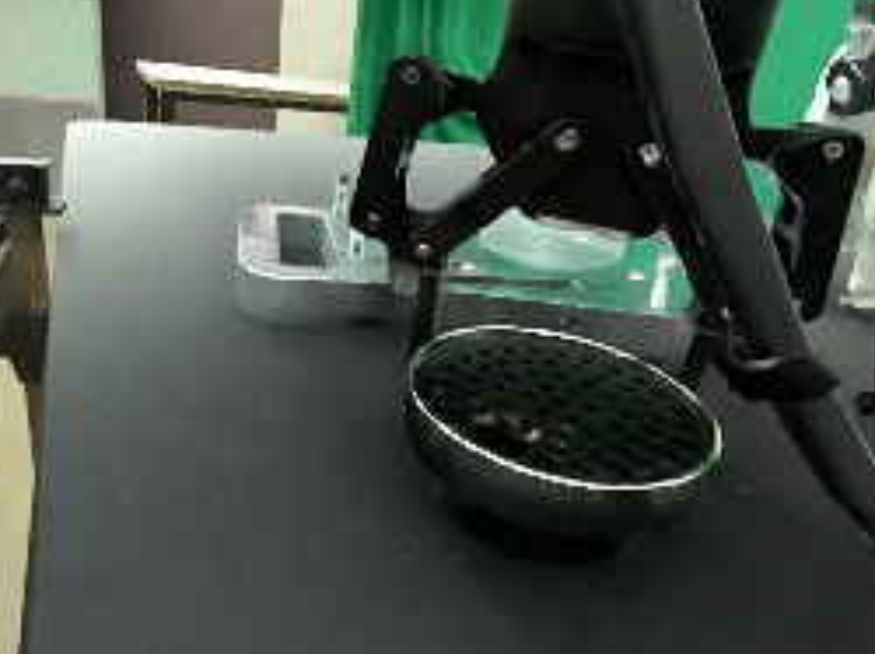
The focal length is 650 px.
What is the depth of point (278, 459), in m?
0.205
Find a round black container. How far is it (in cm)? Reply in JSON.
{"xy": [495, 494], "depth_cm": 15.8}
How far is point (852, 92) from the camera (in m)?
0.356
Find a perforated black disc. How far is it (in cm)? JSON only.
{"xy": [537, 435], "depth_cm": 17.2}
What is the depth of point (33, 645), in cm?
13.6
